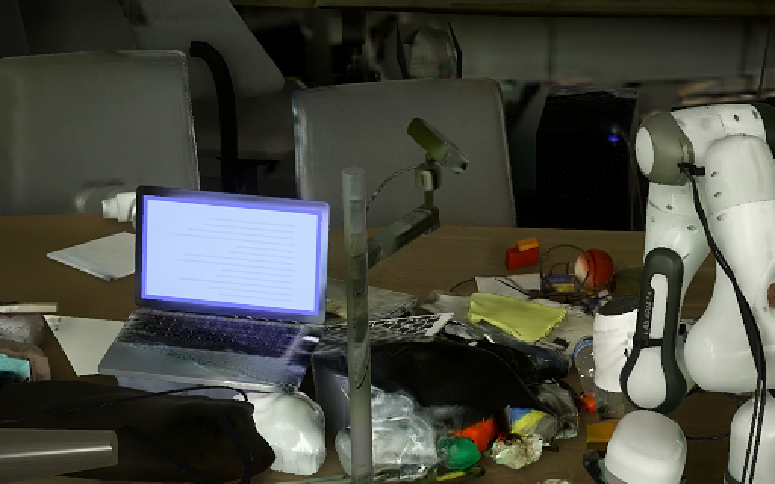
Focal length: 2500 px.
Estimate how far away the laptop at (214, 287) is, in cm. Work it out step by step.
Physical size: about 34.5 cm
Endpoints: (135, 279), (326, 299)
Apparent size = sqrt((326 - 135)^2 + (299 - 279)^2) = 192 px
Distance = focal length * physical size / apparent size = 2500 * 34.5 / 192 = 449.2 cm
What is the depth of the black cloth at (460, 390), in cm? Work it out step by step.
Physical size: about 14.2 cm
Endpoints: (451, 427), (472, 346)
Apparent size = sqrt((472 - 451)^2 + (427 - 346)^2) = 84 px
Distance = focal length * physical size / apparent size = 2500 * 14.2 / 84 = 422.6 cm
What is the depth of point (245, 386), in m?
4.174
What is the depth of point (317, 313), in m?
4.352
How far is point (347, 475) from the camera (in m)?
4.095
